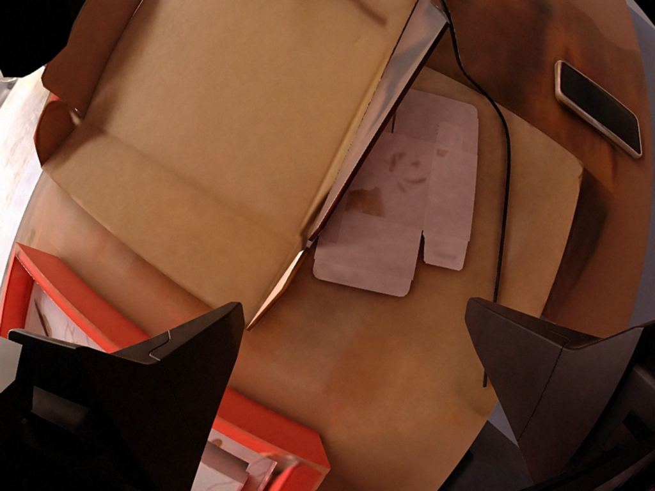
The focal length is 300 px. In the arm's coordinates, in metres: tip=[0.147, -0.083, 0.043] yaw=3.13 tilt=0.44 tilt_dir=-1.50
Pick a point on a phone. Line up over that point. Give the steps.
Phone: pixel (590, 101)
Spot straight below the gripper: (350, 301)
Offset right in the picture: about 0.313 m
Offset up in the picture: about 0.223 m
Picture right, in the arm's axes = (cos(yaw), sin(yaw)) = (cos(3.13), sin(3.13)) = (-1.000, 0.012)
Picture up, in the arm's axes = (-sin(yaw), cos(yaw)) = (-0.012, -1.000)
Move = offset right * picture right + offset up * picture up = 0.313 * (-1.000, 0.012) + 0.223 * (-0.012, -1.000) = (-0.316, -0.219) m
Goal = tip + move = (0.147, -0.083) + (-0.316, -0.219) = (-0.169, -0.302) m
Length of the move = sqrt((-0.316)^2 + (-0.219)^2) = 0.384 m
Lined up before the move (within 0.02 m)? 0.384 >= 0.02, so no
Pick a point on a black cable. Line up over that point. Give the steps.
Black cable: pixel (458, 59)
Spot straight below the gripper: (350, 301)
Offset right in the picture: about 0.097 m
Offset up in the picture: about 0.194 m
Picture right, in the arm's axes = (cos(yaw), sin(yaw)) = (cos(3.13), sin(3.13)) = (-1.000, 0.012)
Picture up, in the arm's axes = (-sin(yaw), cos(yaw)) = (-0.012, -1.000)
Move = offset right * picture right + offset up * picture up = 0.097 * (-1.000, 0.012) + 0.194 * (-0.012, -1.000) = (-0.099, -0.193) m
Goal = tip + move = (0.147, -0.083) + (-0.099, -0.193) = (0.048, -0.276) m
Length of the move = sqrt((-0.099)^2 + (-0.193)^2) = 0.217 m
Lined up before the move (within 0.02 m)? 0.217 >= 0.02, so no
